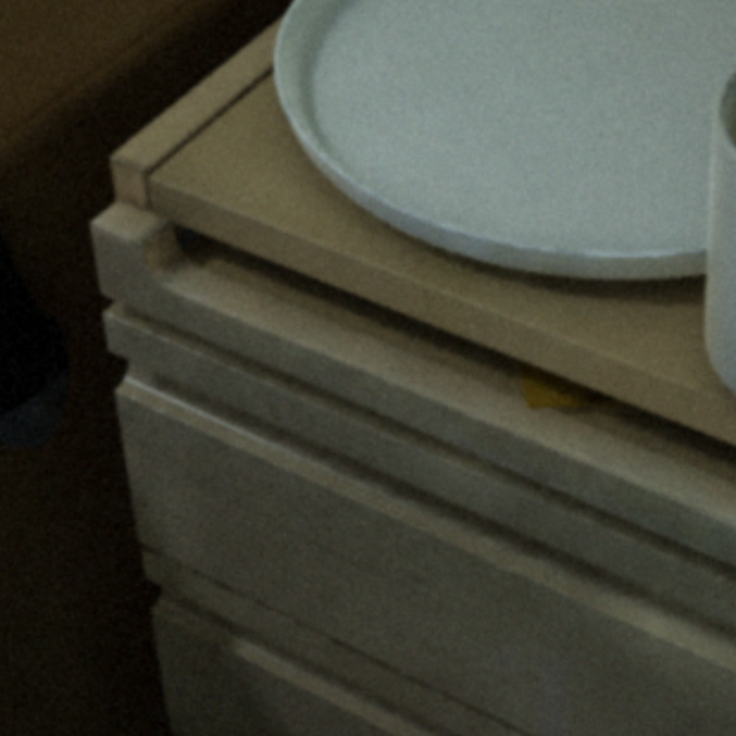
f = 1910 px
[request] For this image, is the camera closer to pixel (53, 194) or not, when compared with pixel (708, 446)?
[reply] nope
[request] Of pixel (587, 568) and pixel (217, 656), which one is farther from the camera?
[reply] pixel (217, 656)
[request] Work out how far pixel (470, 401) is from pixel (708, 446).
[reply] 86mm
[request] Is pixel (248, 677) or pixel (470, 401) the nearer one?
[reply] pixel (470, 401)
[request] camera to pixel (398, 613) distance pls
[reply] 780mm
